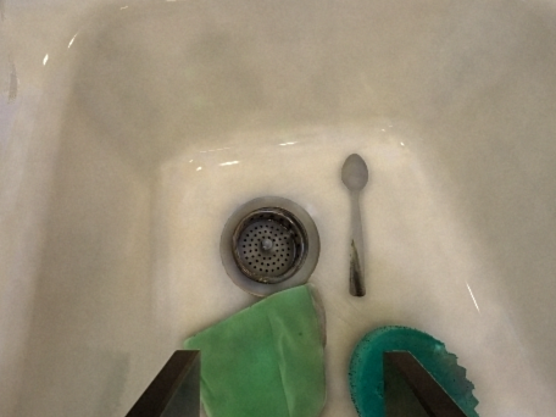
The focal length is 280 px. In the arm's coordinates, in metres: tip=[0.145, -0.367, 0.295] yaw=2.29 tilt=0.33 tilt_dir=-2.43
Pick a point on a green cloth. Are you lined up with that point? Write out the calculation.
Green cloth: pixel (259, 365)
Spot straight below the gripper: (283, 327)
Gap right in the image ≈ -0.023 m
Gap up in the image ≈ -0.032 m
Image right, in the arm's axes = (cos(yaw), sin(yaw)) = (cos(2.29), sin(2.29)) = (-0.659, 0.752)
Image up, in the arm's axes = (-sin(yaw), cos(yaw)) = (-0.752, -0.659)
Move = gap right × image right + gap up × image up = -0.023 × (-0.659, 0.752) + (-0.032) × (-0.752, -0.659) = (0.039, 0.004) m
New position = tip + move = (0.145, -0.367) + (0.039, 0.004) = (0.184, -0.363) m
Distance to move = √(0.039² + 0.004²) = 0.039 m
Lined up (within 0.02 m)? 0.039 ≥ 0.02, so no
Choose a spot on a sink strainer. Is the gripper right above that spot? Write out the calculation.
Sink strainer: pixel (265, 245)
Spot straight below the gripper: (283, 327)
Gap right in the image ≈ -0.021 m
Gap up in the image ≈ 0.082 m
Image right, in the arm's axes = (cos(yaw), sin(yaw)) = (cos(2.29), sin(2.29)) = (-0.659, 0.752)
Image up, in the arm's axes = (-sin(yaw), cos(yaw)) = (-0.752, -0.659)
Move = gap right × image right + gap up × image up = -0.021 × (-0.659, 0.752) + 0.082 × (-0.752, -0.659) = (-0.048, -0.070) m
New position = tip + move = (0.145, -0.367) + (-0.048, -0.070) = (0.097, -0.437) m
Distance to move = √((-0.048)² + (-0.070)²) = 0.085 m
Lined up (within 0.02 m)? 0.085 ≥ 0.02, so no
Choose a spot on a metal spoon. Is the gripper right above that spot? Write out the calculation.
Metal spoon: pixel (360, 174)
Spot straight below the gripper: (283, 327)
Gap right in the image ≈ 0.099 m
Gap up in the image ≈ 0.169 m
Image right, in the arm's axes = (cos(yaw), sin(yaw)) = (cos(2.29), sin(2.29)) = (-0.659, 0.752)
Image up, in the arm's axes = (-sin(yaw), cos(yaw)) = (-0.752, -0.659)
Move = gap right × image right + gap up × image up = 0.099 × (-0.659, 0.752) + 0.169 × (-0.752, -0.659) = (-0.192, -0.037) m
New position = tip + move = (0.145, -0.367) + (-0.192, -0.037) = (-0.047, -0.404) m
Distance to move = √((-0.192)² + (-0.037)²) = 0.196 m
Lined up (within 0.02 m)? 0.196 ≥ 0.02, so no
